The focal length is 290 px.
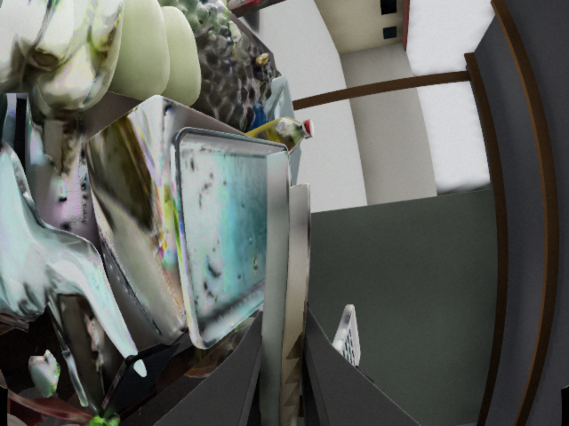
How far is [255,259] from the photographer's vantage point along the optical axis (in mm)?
361

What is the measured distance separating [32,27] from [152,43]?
0.22m

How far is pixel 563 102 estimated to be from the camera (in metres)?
0.86

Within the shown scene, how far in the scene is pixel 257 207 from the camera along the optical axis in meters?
0.38

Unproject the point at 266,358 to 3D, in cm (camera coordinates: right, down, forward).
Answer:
(-0.6, 5.1, 9.2)

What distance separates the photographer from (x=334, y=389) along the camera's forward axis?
0.198 feet

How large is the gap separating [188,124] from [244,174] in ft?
0.39

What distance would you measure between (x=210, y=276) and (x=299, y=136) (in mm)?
379

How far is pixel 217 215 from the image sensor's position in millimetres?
291

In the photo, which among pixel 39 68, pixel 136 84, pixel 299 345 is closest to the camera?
pixel 299 345

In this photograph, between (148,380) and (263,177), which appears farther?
(263,177)

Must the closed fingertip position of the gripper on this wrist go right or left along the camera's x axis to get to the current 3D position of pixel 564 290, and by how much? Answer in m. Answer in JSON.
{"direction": "right", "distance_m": 1.562}

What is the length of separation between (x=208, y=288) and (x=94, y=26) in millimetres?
322

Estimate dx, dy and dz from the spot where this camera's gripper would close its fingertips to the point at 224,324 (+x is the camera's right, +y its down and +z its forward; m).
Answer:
(-0.058, 0.063, 0.142)

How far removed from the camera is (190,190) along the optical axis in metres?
0.26

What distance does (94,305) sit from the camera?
23.3 centimetres

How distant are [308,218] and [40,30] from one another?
11.66 inches

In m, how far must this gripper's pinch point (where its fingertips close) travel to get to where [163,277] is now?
0.16

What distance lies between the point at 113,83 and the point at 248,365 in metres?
0.44

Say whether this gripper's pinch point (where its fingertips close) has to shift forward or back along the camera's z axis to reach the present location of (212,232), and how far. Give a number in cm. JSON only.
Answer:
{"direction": "forward", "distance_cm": 16.1}

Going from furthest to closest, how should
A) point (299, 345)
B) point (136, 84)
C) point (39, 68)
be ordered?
1. point (136, 84)
2. point (39, 68)
3. point (299, 345)

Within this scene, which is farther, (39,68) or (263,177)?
(263,177)

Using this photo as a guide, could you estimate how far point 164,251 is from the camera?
0.745 feet

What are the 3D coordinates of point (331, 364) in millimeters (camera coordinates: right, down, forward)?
(13, 42, 72)

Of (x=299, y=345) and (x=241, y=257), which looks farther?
(x=241, y=257)

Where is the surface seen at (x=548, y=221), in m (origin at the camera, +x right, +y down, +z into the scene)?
(1.461, 0.047, 1.118)

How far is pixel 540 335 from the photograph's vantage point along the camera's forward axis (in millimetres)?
1151
